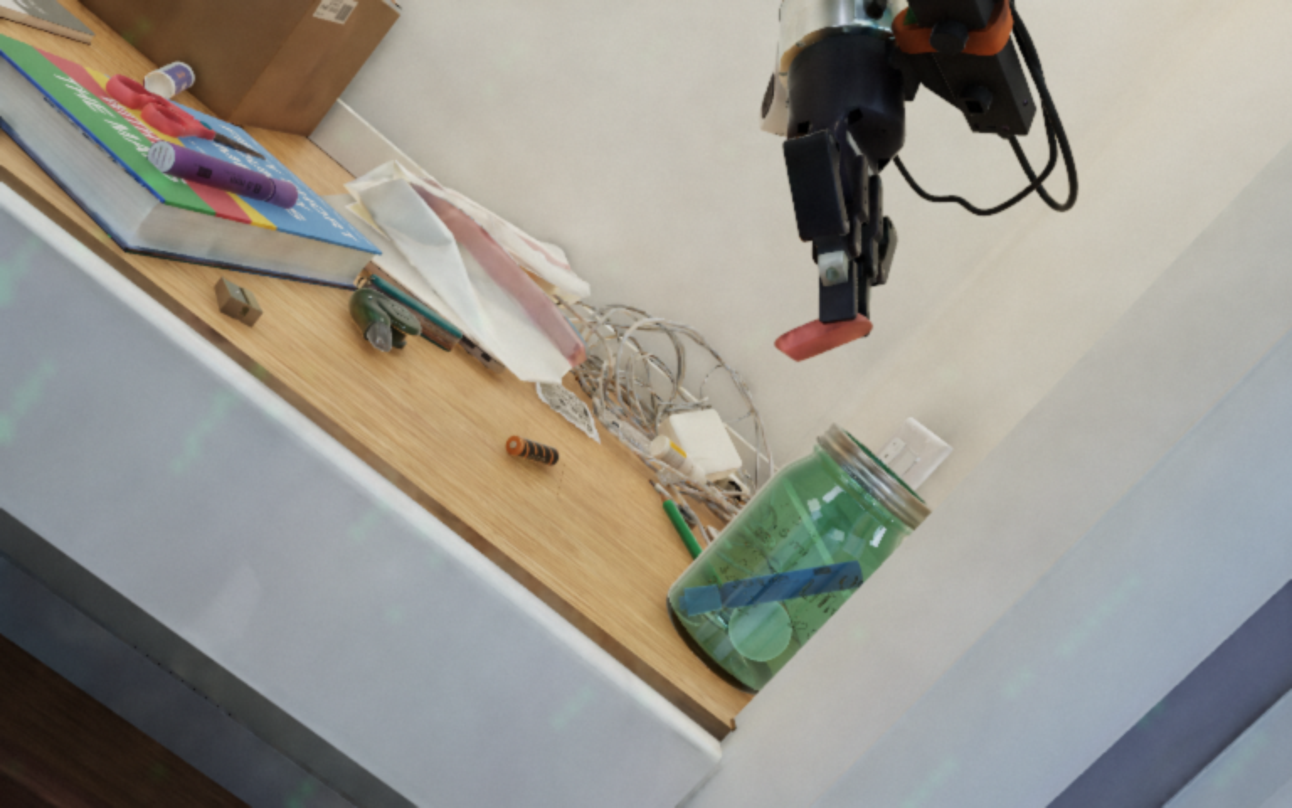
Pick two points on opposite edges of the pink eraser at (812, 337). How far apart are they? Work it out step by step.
True size: about 5.4 cm
Edges: (780, 351), (866, 317)
Apparent size = sqrt((866 - 780)^2 + (351 - 317)^2) = 92 px
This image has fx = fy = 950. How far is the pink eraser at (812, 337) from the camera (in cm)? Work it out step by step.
Distance from the camera = focal length * true size / apparent size = 950 * 5.4 / 92 = 55.8 cm
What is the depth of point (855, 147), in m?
0.579
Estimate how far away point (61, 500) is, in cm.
49.4
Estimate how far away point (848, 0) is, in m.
0.585
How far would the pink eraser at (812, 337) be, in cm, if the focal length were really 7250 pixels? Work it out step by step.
Distance from the camera = focal length * true size / apparent size = 7250 * 5.4 / 92 = 425.5 cm
